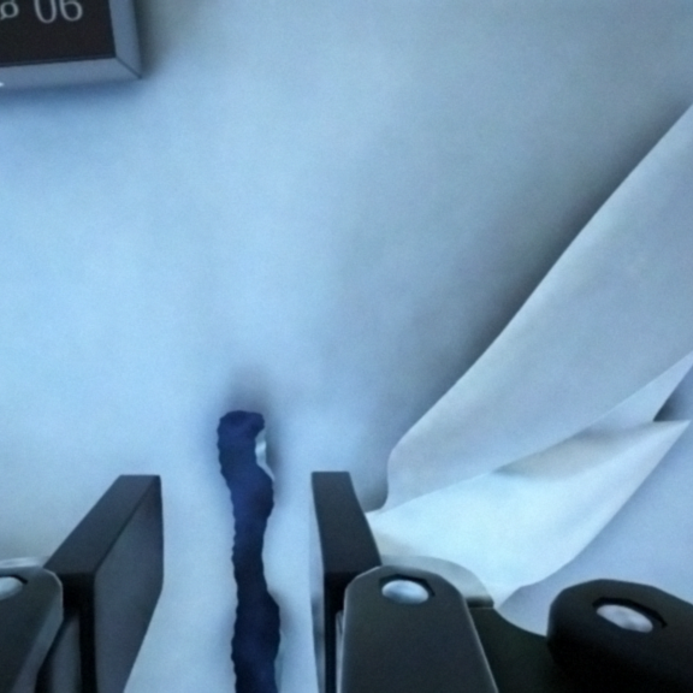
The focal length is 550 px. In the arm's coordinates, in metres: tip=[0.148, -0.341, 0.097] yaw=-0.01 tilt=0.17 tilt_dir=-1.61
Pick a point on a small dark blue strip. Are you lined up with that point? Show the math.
Small dark blue strip: pixel (250, 641)
Where the gripper would land: (249, 447)
Offset right in the image ≈ 0.000 m
Offset up in the image ≈ -0.059 m
Image right, in the arm's axes = (cos(yaw), sin(yaw)) = (cos(-0.01), sin(-0.01)) = (1.000, -0.010)
Image up, in the arm's axes = (-sin(yaw), cos(yaw)) = (0.010, 1.000)
Move = offset right * image right + offset up * image up = 0.000 * (1.000, -0.010) + (-0.059) * (0.010, 1.000) = (-0.001, -0.059) m
New position = tip + move = (0.148, -0.341) + (-0.001, -0.059) = (0.147, -0.400) m
Distance to move = sqrt((-0.001)^2 + (-0.059)^2) = 0.059 m
Lined up (within 0.02 m)? 0.059 >= 0.02, so no
